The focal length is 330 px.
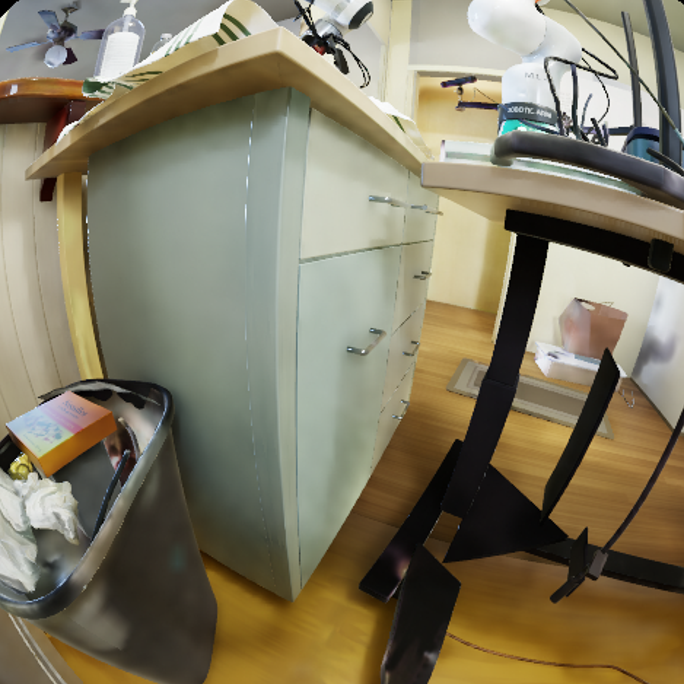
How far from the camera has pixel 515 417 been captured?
1387mm

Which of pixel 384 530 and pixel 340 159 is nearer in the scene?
pixel 340 159

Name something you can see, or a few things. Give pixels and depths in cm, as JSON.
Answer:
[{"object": "cupboard door", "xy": [352, 327], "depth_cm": 49.0}, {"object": "drawer", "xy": [343, 201], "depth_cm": 37.0}, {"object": "carton", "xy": [67, 438], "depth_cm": 26.9}]

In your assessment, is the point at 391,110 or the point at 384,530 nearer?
the point at 391,110

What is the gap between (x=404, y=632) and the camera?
1.403 feet

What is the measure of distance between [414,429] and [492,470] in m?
0.461

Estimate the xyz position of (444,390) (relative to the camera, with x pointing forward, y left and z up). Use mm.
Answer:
(1610, -514, -241)

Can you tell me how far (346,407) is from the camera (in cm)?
54.7

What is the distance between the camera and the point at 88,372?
0.603 metres

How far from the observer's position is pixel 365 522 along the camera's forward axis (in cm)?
84.4

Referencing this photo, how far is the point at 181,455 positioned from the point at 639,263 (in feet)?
2.380

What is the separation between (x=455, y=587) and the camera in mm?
515

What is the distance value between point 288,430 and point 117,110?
0.408 metres

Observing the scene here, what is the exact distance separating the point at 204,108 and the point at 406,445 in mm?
1181

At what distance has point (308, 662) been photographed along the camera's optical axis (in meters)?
0.453

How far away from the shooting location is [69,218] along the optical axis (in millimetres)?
483

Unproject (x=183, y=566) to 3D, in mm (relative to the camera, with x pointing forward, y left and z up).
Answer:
(382, 243, -336)
